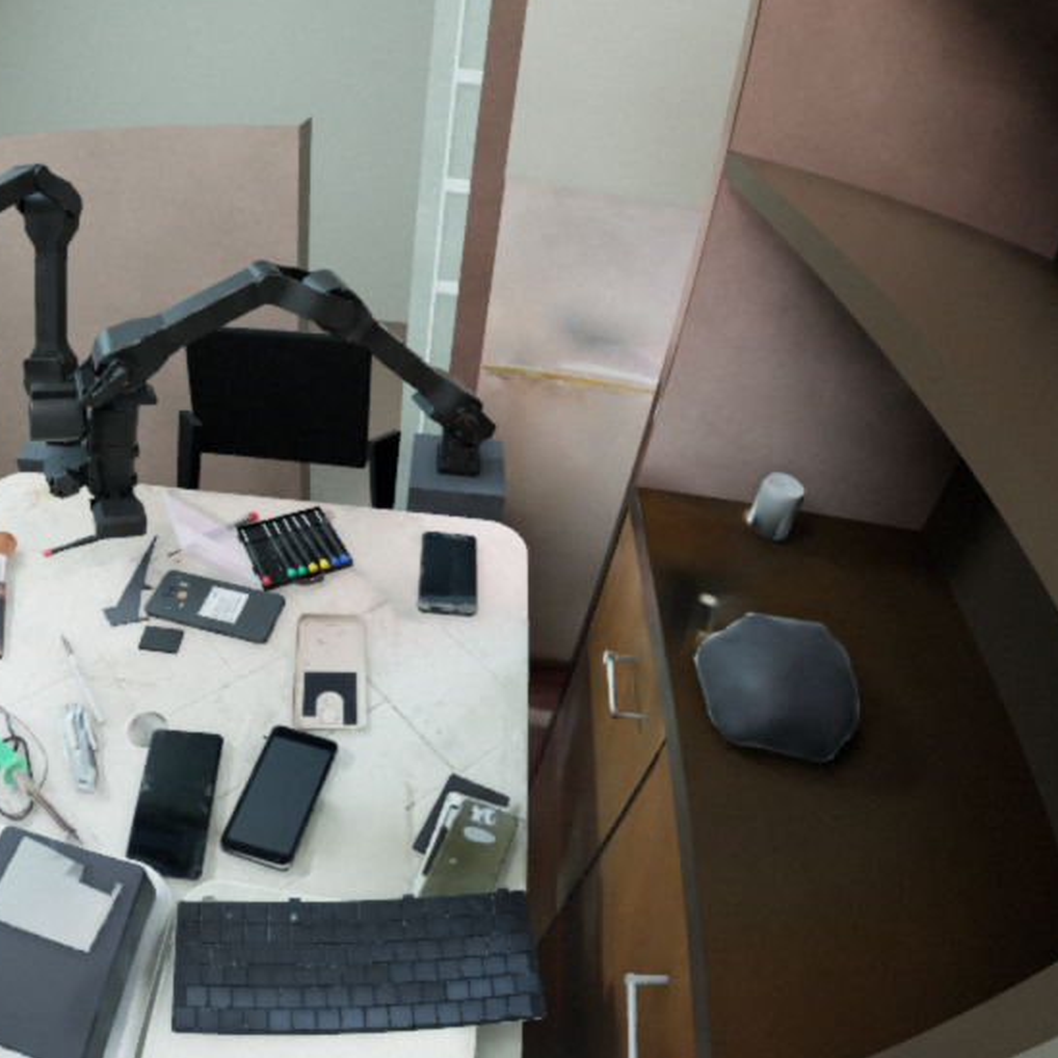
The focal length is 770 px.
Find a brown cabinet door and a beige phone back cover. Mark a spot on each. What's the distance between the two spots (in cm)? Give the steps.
Brown cabinet door: at (600, 737), depth ≈ 83.0 cm
Beige phone back cover: at (336, 675), depth ≈ 82.8 cm
Gap in the image plane ≈ 30.2 cm
Depth gap = 83.0 - 82.8 = 0.2 cm
Straight-line distance = √(gap in the image plane² + depth gap²) = √(30.2² + 0.2²) = 30.2 cm
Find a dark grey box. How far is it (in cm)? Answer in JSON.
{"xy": [54, 920], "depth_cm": 50.9}
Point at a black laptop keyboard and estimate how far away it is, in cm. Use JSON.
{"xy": [311, 981], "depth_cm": 54.2}
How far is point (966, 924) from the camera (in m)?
0.451
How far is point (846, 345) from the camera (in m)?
0.666
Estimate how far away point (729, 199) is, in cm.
58.5
